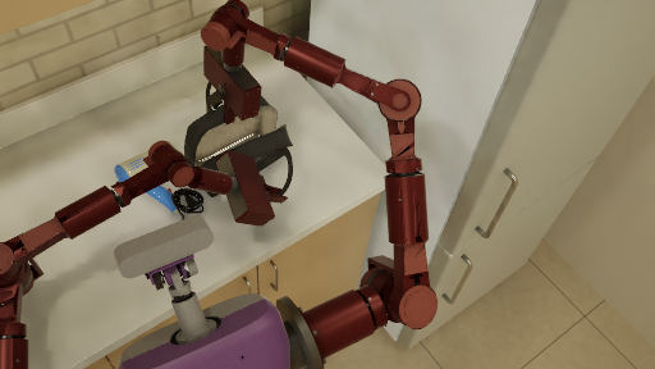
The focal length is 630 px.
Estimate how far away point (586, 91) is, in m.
1.383
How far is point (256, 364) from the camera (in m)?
1.043
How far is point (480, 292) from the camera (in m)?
2.328
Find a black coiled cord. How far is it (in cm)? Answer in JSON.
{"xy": [177, 197], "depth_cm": 151.8}
